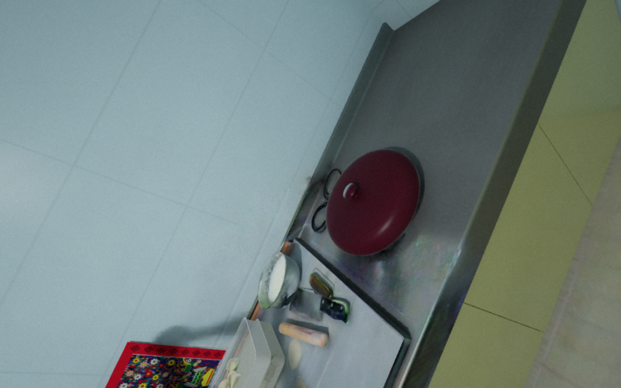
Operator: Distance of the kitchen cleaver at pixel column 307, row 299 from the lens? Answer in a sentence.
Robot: Relative to the camera, the kitchen cleaver at pixel column 307, row 299 sits at a depth of 68.2 centimeters.
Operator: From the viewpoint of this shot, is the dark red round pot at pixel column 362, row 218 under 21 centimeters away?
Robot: no
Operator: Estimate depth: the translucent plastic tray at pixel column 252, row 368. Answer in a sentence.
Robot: By my estimate, the translucent plastic tray at pixel column 252, row 368 is 60.4 centimeters from the camera.
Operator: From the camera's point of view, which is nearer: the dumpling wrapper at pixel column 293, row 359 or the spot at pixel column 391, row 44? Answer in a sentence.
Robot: From the camera's viewpoint, the closer of the dumpling wrapper at pixel column 293, row 359 and the spot at pixel column 391, row 44 is the dumpling wrapper at pixel column 293, row 359.
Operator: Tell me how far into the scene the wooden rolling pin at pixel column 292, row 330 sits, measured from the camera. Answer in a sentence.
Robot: In camera coordinates, the wooden rolling pin at pixel column 292, row 330 has a depth of 64.0 centimeters.
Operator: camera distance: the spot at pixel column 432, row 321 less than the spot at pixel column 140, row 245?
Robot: yes
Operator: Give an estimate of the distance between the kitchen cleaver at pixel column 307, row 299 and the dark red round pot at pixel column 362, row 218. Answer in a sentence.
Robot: From the kitchen cleaver at pixel column 307, row 299 to the dark red round pot at pixel column 362, row 218 it is 33.2 centimeters.
